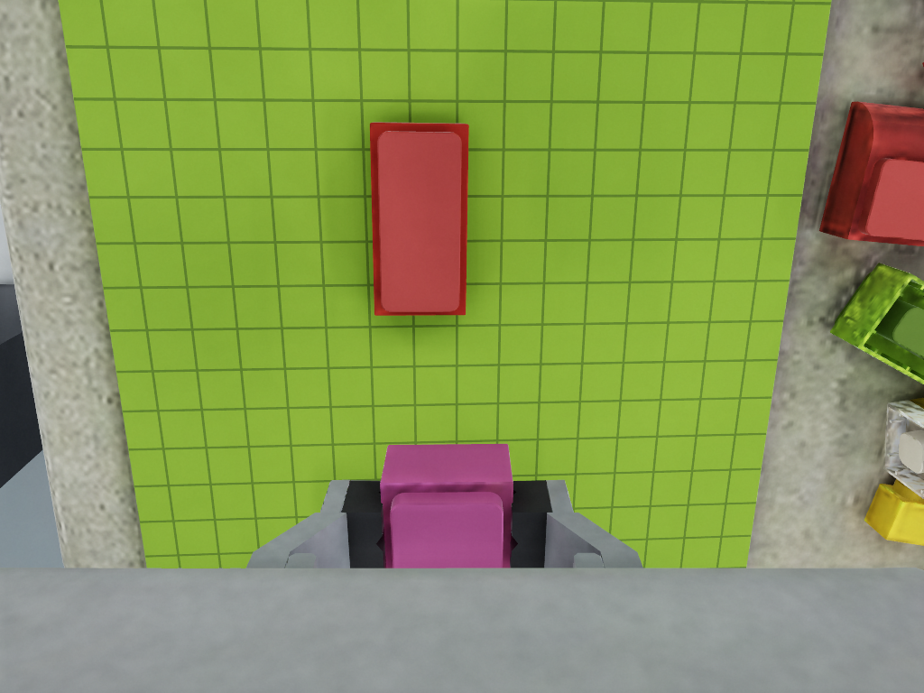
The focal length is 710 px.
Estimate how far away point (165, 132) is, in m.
0.240
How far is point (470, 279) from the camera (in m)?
0.263
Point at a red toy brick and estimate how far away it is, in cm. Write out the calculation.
Position in the image: (403, 282)
Edges: (419, 122), (419, 315)
Size in the image = 315 − 122 = 193 px
Real size ≈ 6.3 cm
Depth = focal length × real size / size in the image = 710 × 6.3 / 193 = 23.2 cm
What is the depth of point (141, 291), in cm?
25.6
